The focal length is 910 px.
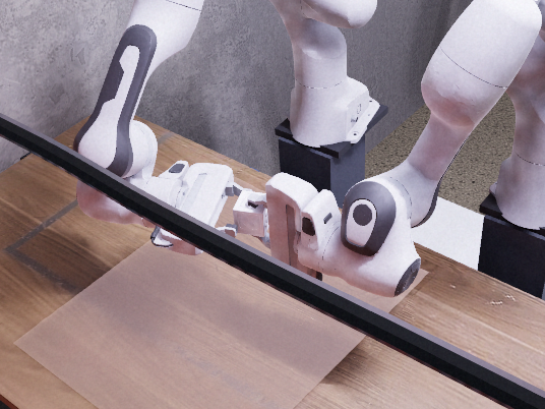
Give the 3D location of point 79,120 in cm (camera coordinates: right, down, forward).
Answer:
(-46.1, -20.1, 216.1)

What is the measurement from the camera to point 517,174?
1.710m

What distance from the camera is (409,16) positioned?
3.251 meters

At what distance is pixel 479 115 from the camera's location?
4.143 feet

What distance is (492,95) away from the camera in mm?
1238

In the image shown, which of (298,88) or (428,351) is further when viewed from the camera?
(298,88)

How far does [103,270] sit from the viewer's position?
1.739 m

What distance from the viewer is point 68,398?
1502 mm

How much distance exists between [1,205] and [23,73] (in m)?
0.295

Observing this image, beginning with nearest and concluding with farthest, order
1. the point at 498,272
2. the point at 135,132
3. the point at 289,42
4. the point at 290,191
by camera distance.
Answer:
the point at 290,191
the point at 135,132
the point at 498,272
the point at 289,42

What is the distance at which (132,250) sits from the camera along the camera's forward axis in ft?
5.830

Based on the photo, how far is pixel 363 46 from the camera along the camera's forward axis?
3.078 meters

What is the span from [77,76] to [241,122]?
27.12 inches

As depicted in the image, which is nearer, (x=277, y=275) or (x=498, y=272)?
(x=277, y=275)

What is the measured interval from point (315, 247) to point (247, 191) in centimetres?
18.1

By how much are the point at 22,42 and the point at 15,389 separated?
0.790 metres

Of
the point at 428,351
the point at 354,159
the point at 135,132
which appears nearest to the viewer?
the point at 428,351

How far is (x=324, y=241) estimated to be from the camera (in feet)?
4.599

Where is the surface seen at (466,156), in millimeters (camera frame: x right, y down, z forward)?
(705, -175, 3343)

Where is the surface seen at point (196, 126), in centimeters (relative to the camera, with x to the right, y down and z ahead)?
(-21.1, -21.7, 252.6)

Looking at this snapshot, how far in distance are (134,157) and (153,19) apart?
8.71 inches

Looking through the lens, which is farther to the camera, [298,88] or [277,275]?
[298,88]

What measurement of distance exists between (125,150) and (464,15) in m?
0.558
